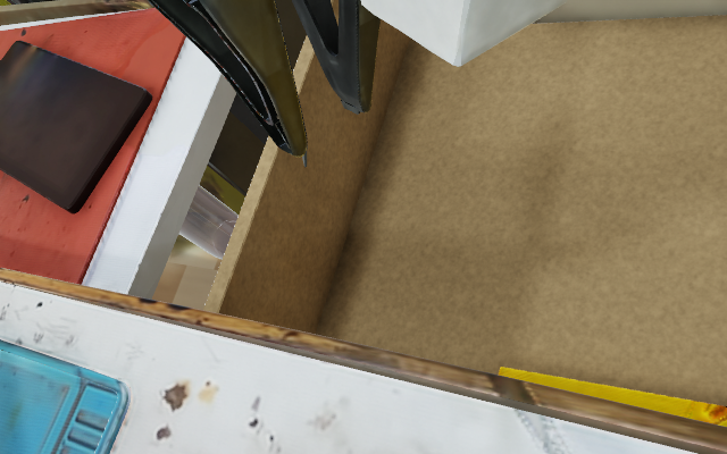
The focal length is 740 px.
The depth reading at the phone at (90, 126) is 40.6 centimeters.
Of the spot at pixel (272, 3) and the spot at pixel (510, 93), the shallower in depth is the spot at pixel (272, 3).
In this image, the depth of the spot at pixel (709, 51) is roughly 36.1 centimeters.
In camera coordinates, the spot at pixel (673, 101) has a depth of 35.8 centimeters.
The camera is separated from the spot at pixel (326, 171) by 38.4 centimeters.
